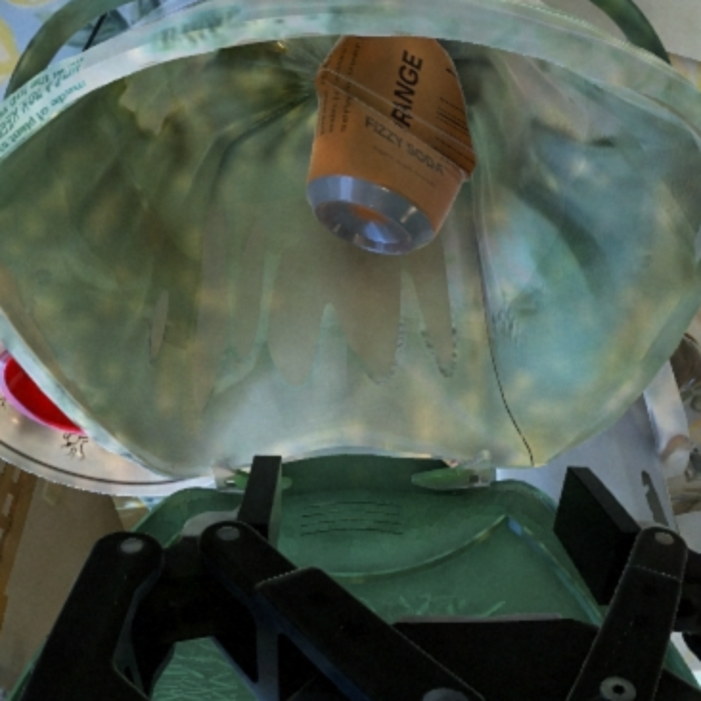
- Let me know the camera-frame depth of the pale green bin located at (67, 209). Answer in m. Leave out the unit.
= 0.246
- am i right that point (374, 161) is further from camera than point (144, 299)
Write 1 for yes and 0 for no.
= 0
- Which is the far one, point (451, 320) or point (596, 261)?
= point (451, 320)
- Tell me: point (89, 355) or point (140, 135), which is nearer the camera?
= point (89, 355)
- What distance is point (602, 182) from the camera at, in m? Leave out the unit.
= 0.223
